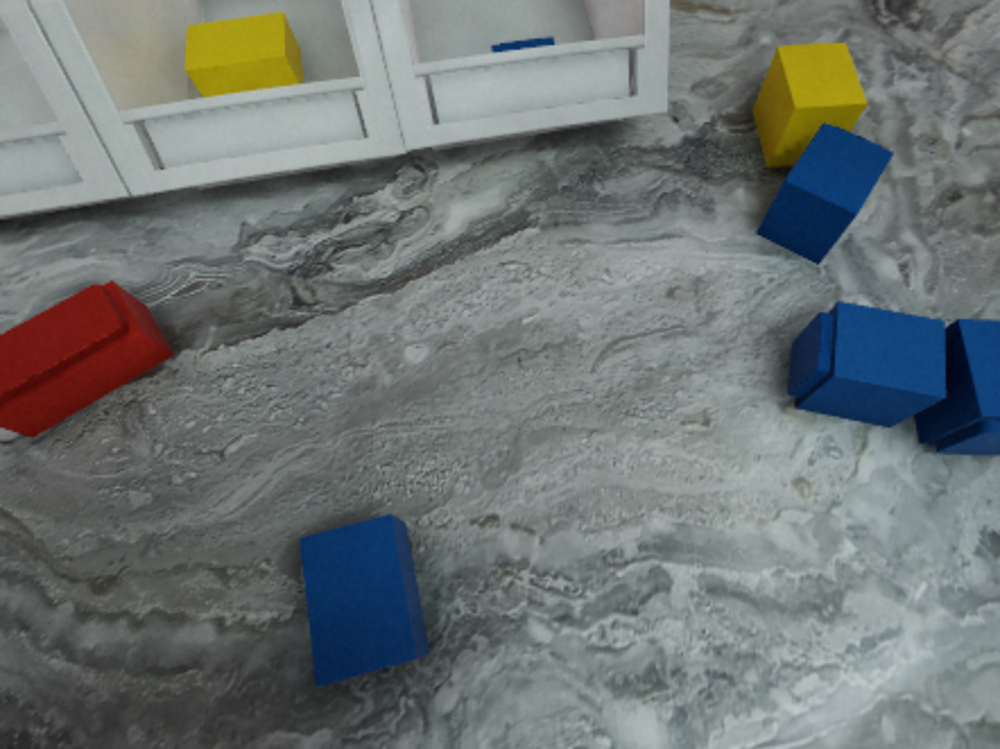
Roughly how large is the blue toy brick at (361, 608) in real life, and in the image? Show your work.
Real span ~ 4.8 cm
Opposite edges: (347, 525), (373, 671)
Span in pixels = sqrt((373 - 347)**2 + (671 - 525)**2) = 148 px
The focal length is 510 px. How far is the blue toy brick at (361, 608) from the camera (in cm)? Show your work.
Depth = focal length * real span / span in pixels = 510 * 4.8 / 148 = 16.5 cm
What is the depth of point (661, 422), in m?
0.21
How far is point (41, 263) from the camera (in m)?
0.24
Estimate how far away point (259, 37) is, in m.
0.25
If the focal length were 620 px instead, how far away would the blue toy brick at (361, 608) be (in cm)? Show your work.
Depth = focal length * real span / span in pixels = 620 * 4.8 / 148 = 20.1 cm
